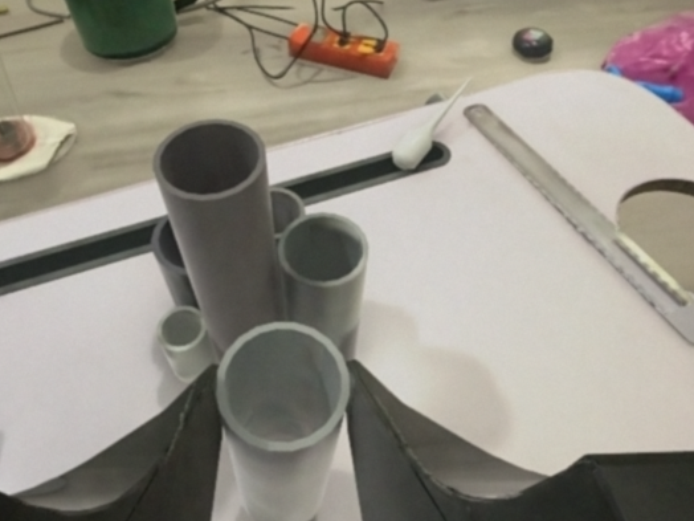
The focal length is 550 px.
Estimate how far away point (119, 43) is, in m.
0.811
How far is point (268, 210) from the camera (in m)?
0.172
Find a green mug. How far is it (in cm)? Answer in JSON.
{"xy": [142, 11], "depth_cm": 78.9}
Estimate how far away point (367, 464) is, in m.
0.116
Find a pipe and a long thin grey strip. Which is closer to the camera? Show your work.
Pipe: at (297, 381), depth ≈ 16.9 cm
Long thin grey strip: at (637, 272), depth ≈ 29.0 cm
Compare the depths: 16.9 < 29.0
Closer: pipe
